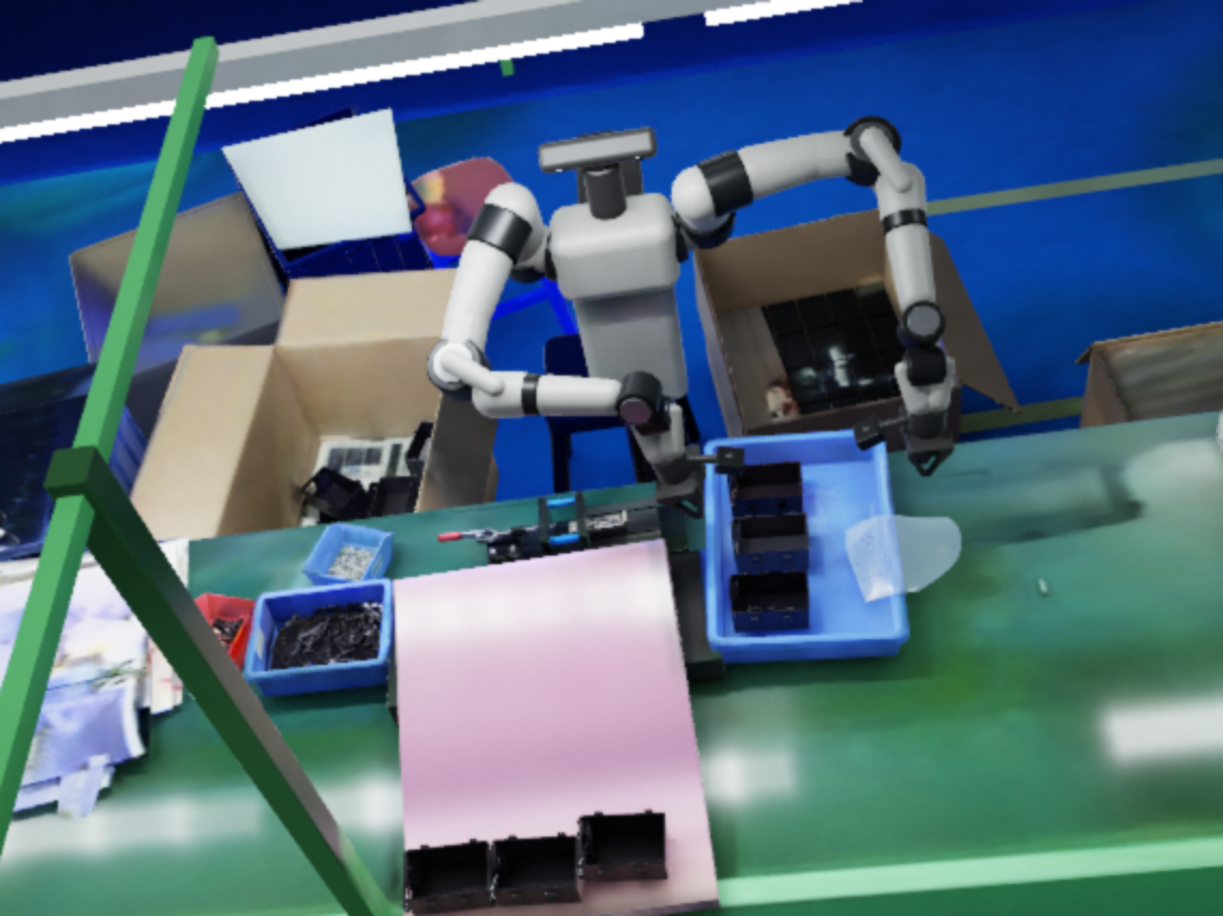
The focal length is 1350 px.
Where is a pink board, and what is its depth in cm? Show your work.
Pixel: (550, 702)
Edge pixels: (401, 765), (692, 722)
Size in pixels = √((692 - 401)² + (765 - 722)²) = 294 px
True size ≈ 44.8 cm
Depth = focal length · true size / size in pixels = 1350 · 44.8 / 294 = 205.7 cm
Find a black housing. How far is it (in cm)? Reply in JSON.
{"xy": [337, 488], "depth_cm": 305.0}
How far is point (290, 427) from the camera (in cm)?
307.8
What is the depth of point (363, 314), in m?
3.017
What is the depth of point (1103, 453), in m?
2.300
